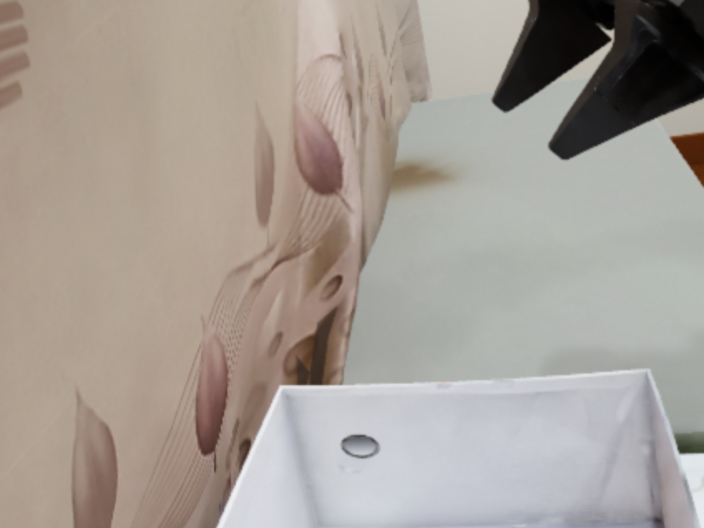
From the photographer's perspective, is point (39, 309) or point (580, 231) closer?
point (39, 309)

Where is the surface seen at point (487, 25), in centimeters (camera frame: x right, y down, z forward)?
(32.8, -57.8, 205.9)

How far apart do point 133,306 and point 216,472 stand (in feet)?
0.668

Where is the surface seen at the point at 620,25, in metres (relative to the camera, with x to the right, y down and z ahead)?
(0.116, -0.103, 0.364)

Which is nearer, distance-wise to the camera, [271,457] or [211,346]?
[271,457]

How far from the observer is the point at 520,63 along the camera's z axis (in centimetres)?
46.8

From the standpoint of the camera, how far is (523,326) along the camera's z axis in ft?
2.690

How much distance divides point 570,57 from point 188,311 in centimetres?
27.4

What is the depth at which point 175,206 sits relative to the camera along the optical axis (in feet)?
1.736

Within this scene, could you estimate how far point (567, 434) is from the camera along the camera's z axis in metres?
0.508

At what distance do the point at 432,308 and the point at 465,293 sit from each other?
1.62 inches

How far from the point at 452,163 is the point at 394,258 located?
28.1 cm

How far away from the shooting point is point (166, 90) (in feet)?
1.725

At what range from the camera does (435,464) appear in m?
0.536

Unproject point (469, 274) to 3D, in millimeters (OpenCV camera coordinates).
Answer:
(126, 12, 929)

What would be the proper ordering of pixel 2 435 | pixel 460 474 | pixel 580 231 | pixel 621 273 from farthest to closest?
pixel 580 231
pixel 621 273
pixel 460 474
pixel 2 435

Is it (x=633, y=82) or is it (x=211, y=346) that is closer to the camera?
(x=633, y=82)

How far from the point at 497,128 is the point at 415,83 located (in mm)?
416

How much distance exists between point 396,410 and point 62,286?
0.710 feet

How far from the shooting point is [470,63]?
2108mm

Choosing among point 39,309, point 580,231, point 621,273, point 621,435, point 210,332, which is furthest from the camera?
point 580,231

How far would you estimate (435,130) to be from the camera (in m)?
1.364

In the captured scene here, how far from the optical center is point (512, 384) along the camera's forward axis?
494mm
